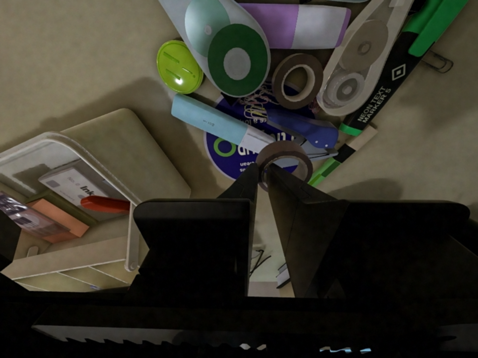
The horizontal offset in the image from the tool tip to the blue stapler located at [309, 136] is 5.3 centimetres to the right.
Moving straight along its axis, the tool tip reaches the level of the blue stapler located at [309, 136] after 6.0 centimetres.
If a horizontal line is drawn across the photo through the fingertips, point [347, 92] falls above it.
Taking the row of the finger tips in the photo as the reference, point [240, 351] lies below it.
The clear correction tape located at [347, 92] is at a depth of 13.4 centimetres.
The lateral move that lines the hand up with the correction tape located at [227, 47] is 2.4 centimetres to the left.
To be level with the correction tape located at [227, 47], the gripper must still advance 4.2 centimetres.
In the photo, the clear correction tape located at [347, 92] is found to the right of the gripper.
